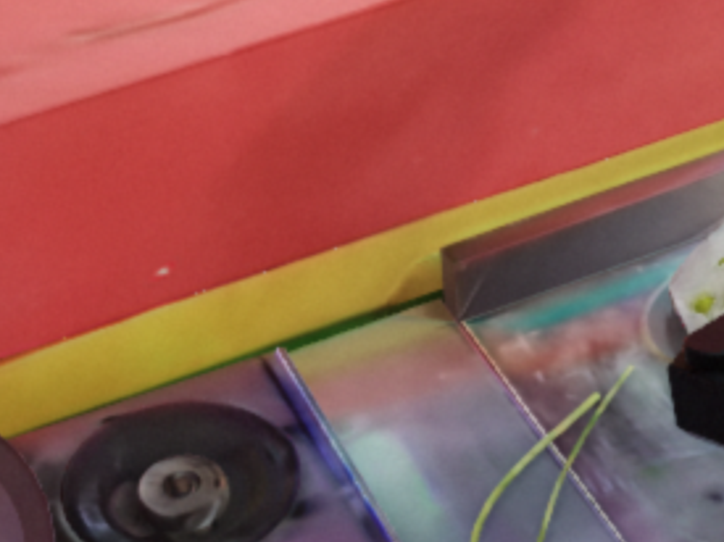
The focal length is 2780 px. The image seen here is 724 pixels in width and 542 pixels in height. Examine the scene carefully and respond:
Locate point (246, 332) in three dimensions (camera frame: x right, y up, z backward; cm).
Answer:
(-12.7, -6.8, -305.5)

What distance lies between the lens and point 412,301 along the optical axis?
3.13m

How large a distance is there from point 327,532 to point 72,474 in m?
0.28

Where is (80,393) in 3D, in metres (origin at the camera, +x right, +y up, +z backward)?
(-0.305, -0.132, -3.010)

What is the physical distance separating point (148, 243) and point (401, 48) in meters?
0.33

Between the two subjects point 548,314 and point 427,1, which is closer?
point 427,1

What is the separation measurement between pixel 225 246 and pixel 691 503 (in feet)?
1.85

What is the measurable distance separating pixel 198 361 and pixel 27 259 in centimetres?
27.4

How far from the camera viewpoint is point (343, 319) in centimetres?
310.3

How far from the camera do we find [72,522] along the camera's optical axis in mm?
2769

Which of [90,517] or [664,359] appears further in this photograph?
[664,359]

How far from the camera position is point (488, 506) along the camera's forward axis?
9.408 feet

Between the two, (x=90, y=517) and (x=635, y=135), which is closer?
(x=90, y=517)

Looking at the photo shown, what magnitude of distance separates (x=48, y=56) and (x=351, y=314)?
0.49 metres

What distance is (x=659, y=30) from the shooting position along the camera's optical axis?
3027mm

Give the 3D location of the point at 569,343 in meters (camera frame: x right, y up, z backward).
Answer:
(0.229, -0.080, -3.055)

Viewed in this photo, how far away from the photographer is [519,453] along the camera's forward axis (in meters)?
2.93

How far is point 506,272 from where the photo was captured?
3080 millimetres

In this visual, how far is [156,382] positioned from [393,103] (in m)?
0.41

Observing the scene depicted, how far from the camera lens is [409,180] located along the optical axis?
9.886 ft

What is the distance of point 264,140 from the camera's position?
2.90m
